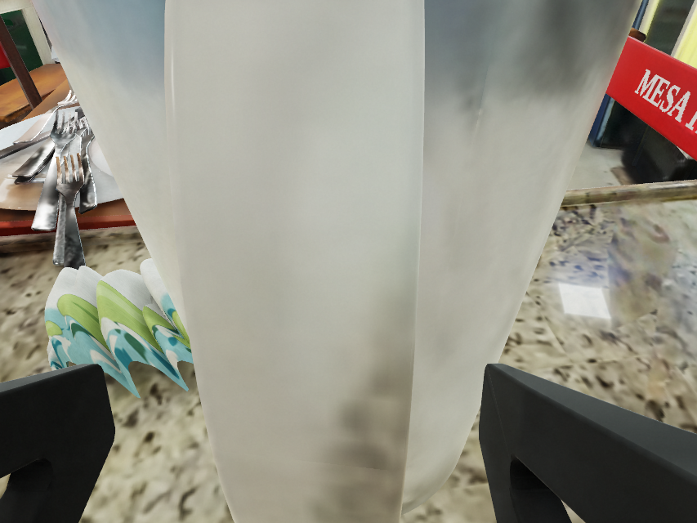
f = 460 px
From the camera, how far is the metal utensil at (75, 255)? Use cm. Tell me briefly.
=> Roughly 37.2 cm.
What depth would a depth sensor at the camera report for the spot at (72, 435)? Use cm. Answer in a sentence.
=> The depth is 6.5 cm.
Report the point-to-point distance between the metal utensil at (75, 255) and the spot at (204, 328). Use cm. Answer in a sentence.
=> I get 38.2 cm.
